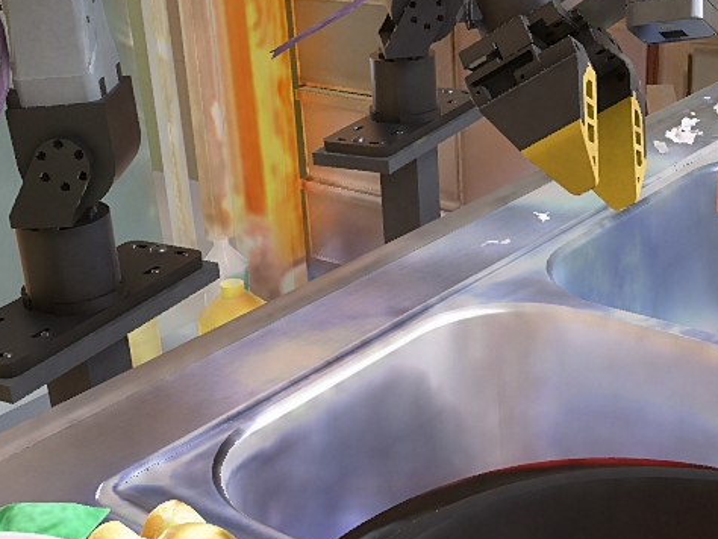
Prompt: Give me the range from the camera to the spot at pixel (44, 74). In millimetres, please. Format: JSON
Response: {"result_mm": 781}

Prompt: how far away is the spot at pixel (550, 401) from the camera in this shot
In millimetres, please. Format: JSON
Response: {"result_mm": 866}

Prompt: Between the spot at pixel (714, 244) and the spot at pixel (44, 74), how far is it (millimetres)? Format: JSON
Response: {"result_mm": 607}

Prompt: Tell me the distance from the camera to the spot at pixel (714, 244). In millimetres, please. Format: JSON
Response: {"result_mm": 1115}

Prompt: How much distance separates the camera from the spot at pixel (693, 507) (millimetres)? Format: JSON
Response: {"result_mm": 456}

Prompt: camera to the spot at pixel (279, 408) distance pls
In millimetres, please. Format: JSON
Response: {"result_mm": 750}

Prompt: Which is closer: the spot at pixel (541, 509), the spot at pixel (88, 309)? Format: JSON
Response: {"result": "spot at pixel (541, 509)"}

